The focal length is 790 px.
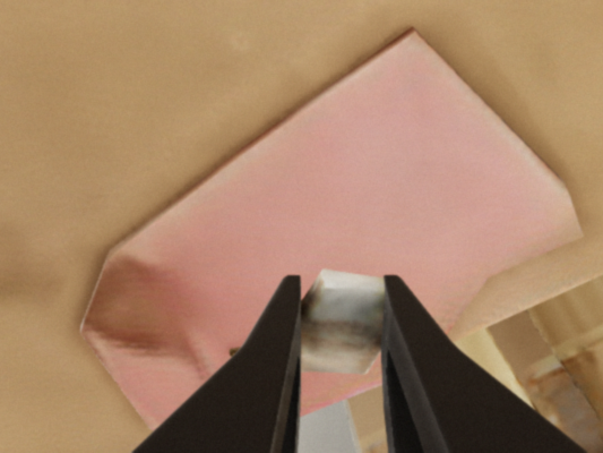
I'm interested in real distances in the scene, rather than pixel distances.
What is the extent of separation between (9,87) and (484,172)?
13.0 cm

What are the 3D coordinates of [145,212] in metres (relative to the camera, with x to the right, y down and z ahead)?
(-0.044, -0.004, 0.224)

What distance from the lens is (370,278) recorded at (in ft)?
0.489

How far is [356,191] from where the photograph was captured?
22.2 centimetres

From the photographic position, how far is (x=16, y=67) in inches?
7.54

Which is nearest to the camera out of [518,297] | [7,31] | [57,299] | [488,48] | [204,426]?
[204,426]

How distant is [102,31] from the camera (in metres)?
0.189

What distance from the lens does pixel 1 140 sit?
0.203 metres

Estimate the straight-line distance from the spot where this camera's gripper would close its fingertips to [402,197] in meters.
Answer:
0.077

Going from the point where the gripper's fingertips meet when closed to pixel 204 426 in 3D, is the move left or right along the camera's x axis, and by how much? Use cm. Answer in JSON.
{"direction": "left", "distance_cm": 2.0}

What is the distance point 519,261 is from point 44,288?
0.148 m

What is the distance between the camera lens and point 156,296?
0.236m

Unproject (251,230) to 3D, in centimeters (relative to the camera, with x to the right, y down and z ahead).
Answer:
(-1.4, 0.1, 22.7)

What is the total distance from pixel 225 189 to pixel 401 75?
5.7 cm

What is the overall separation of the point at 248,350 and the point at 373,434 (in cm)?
78.2

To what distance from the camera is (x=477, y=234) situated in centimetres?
24.0

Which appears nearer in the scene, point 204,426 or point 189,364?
point 204,426

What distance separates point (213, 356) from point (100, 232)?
0.188ft

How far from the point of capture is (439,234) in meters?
0.238

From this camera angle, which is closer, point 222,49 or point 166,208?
point 222,49

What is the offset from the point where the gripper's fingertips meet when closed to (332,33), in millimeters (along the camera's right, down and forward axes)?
(0, -63, 43)

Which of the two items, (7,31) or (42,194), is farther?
(42,194)

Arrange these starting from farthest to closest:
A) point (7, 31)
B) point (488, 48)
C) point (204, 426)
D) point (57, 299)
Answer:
1. point (57, 299)
2. point (488, 48)
3. point (7, 31)
4. point (204, 426)

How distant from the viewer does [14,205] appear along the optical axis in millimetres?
216

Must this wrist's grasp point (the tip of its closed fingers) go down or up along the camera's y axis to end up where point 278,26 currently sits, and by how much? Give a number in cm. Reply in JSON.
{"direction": "up", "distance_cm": 6.4}

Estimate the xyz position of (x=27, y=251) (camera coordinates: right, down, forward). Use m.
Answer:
(-0.078, 0.007, 0.226)

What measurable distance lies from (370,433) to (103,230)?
27.38 inches
